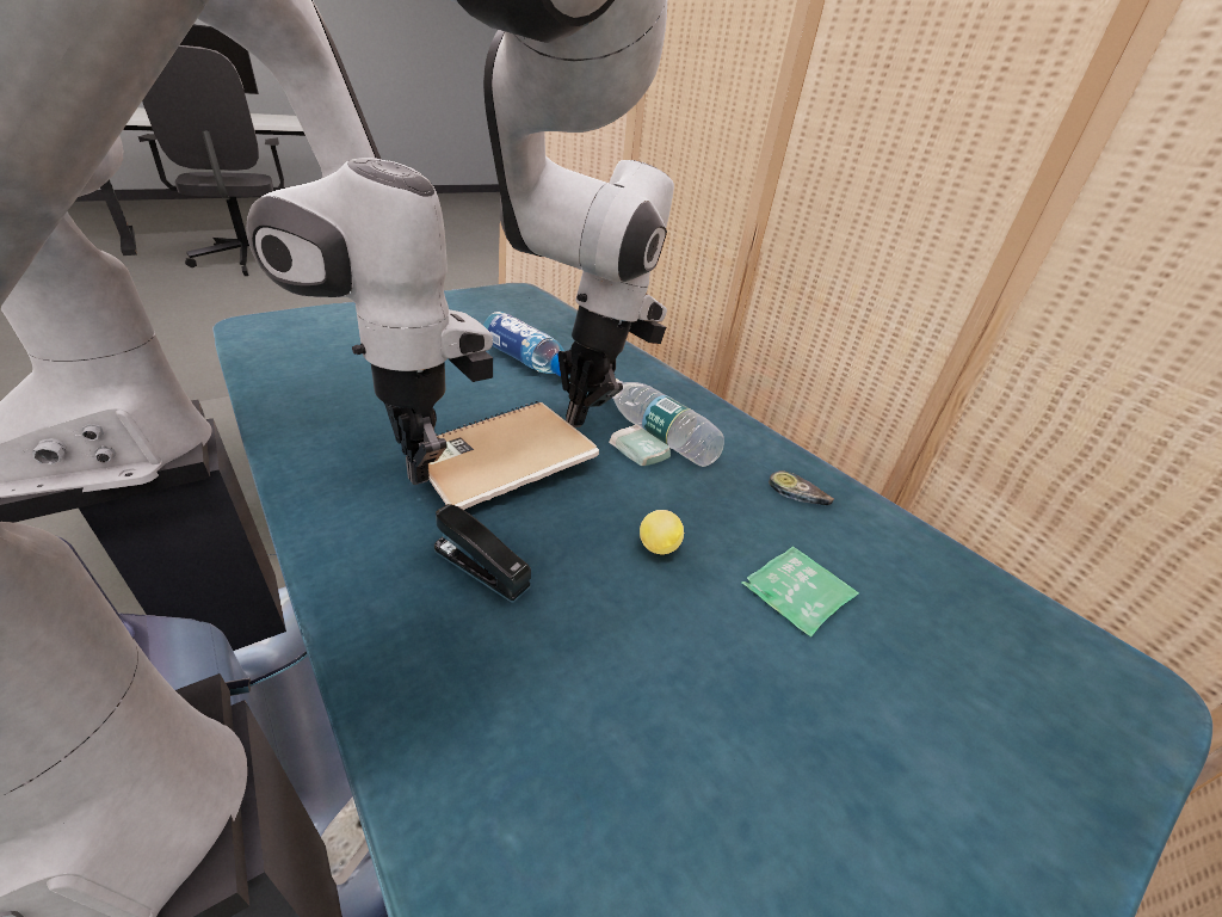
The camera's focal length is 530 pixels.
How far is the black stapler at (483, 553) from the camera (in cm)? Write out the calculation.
Actual span ≈ 12.0 cm
Edges: (435, 522), (529, 584)
Span in the image = √((529 − 435)² + (584 − 522)²) = 113 px
Distance = focal length × actual span / span in the image = 530 × 12.0 / 113 = 56.3 cm
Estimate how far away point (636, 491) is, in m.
0.720
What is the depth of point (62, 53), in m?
0.150
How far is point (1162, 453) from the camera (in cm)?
66.8
